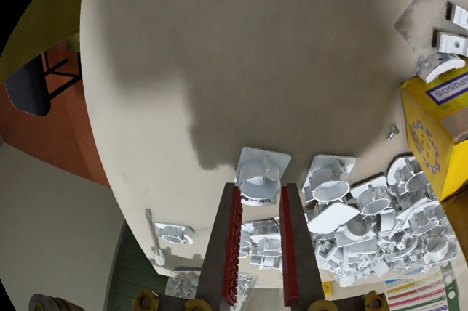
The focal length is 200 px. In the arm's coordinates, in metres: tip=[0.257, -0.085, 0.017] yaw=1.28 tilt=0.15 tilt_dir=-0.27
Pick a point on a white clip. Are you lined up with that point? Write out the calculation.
White clip: pixel (446, 45)
Spot straight below the gripper: (260, 171)
Gap right in the picture ≈ 0.085 m
Gap up in the picture ≈ 0.092 m
Picture right, in the arm's axes = (cos(yaw), sin(yaw)) = (cos(1.28), sin(1.28)) = (0.287, 0.958)
Picture up, in the arm's axes = (-sin(yaw), cos(yaw)) = (-0.958, 0.287)
Move = gap right × picture right + gap up × picture up = 0.085 × (0.287, 0.958) + 0.092 × (-0.958, 0.287) = (-0.064, 0.108) m
New position = tip + move = (0.257, -0.085) + (-0.064, 0.108) = (0.193, 0.023) m
Length of the move = √((-0.064)² + 0.108²) = 0.126 m
Lined up (within 0.02 m)? 0.126 ≥ 0.02, so no
